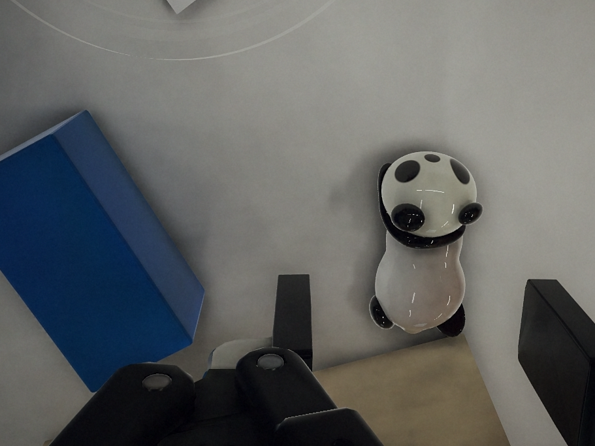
Prompt: Should the end effector go left or right so it's aligned with the spot at pixel x=330, y=335?
Response: left

Prompt: what's the forward distance to the toy panda from the fingertips along the approach axis
Response: ~11 mm

Prompt: How far must I translate sideways so my jaws align with the toy panda?
Response: right by 5 mm

Prompt: Distance the end effector must still advance to draw even with the spot at pixel x=330, y=335?
Response: ~34 mm

Prompt: How much left-right adjustment before the fingers are lined up with the spot at pixel x=371, y=181?
Response: left by 7 mm

Prompt: Is the spot at pixel x=188, y=239 less than 100 mm away from the gripper tips or not?
Response: yes

